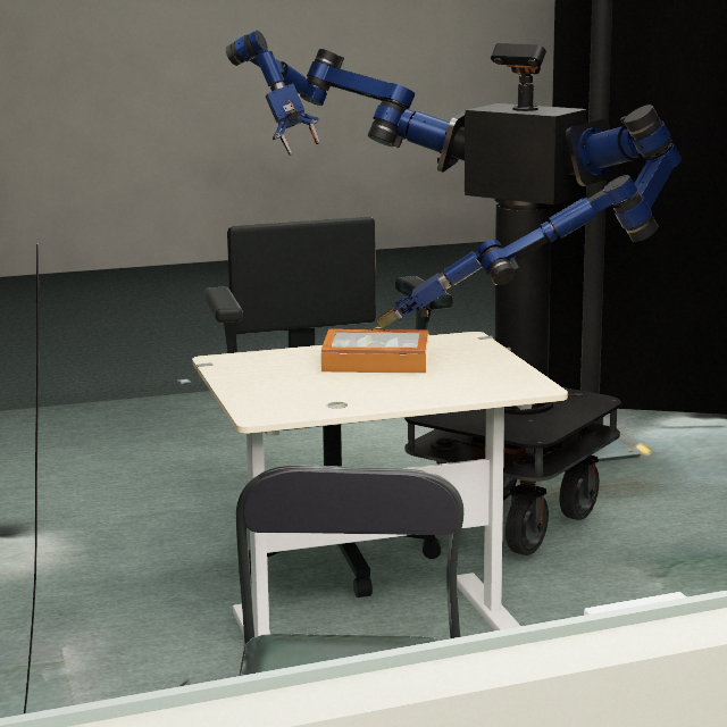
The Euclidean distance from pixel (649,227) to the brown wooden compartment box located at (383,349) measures 0.73 m.
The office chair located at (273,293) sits 4.43 m from the camera.
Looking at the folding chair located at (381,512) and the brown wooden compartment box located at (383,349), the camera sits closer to the folding chair.
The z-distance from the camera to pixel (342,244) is 4.46 m.
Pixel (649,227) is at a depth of 3.82 m.
